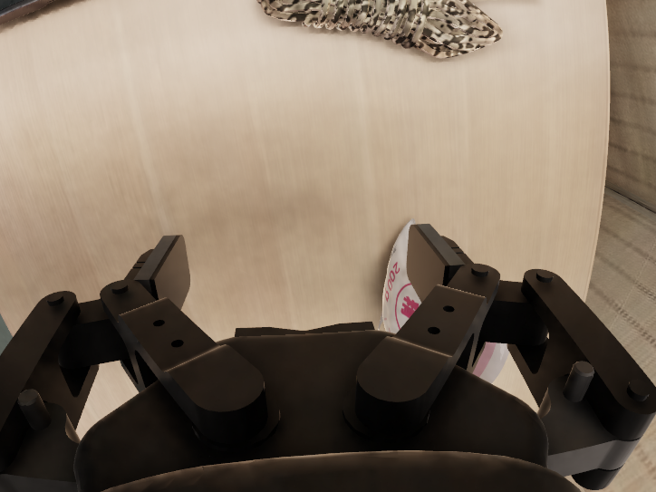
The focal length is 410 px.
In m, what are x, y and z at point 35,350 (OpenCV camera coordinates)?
(-0.065, 0.024, 0.074)

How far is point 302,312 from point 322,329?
1.024 feet

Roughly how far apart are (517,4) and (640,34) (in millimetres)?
394

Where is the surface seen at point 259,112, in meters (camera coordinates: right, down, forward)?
(-0.054, -0.106, 0.312)

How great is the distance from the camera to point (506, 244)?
15.45 inches

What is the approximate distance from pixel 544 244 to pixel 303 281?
0.257 metres

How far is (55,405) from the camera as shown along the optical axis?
6.9 centimetres

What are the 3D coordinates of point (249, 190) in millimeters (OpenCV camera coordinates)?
(-66, -46, 339)

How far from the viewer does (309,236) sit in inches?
14.31

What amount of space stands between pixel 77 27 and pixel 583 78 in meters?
0.458

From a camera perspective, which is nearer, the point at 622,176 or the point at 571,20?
the point at 571,20

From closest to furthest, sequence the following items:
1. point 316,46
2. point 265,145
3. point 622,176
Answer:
point 316,46 → point 265,145 → point 622,176

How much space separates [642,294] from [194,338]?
0.783 meters

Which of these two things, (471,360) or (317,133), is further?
(317,133)

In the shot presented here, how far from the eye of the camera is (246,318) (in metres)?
0.394

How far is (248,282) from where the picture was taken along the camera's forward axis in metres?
0.377

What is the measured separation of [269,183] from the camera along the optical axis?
13.32 inches

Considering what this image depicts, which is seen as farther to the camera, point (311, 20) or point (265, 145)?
point (265, 145)

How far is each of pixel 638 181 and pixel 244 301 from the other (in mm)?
828

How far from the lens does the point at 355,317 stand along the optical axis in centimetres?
40.8

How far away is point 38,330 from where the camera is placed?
0.265ft

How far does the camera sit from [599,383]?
67 mm

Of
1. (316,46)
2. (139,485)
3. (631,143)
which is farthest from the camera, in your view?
(631,143)
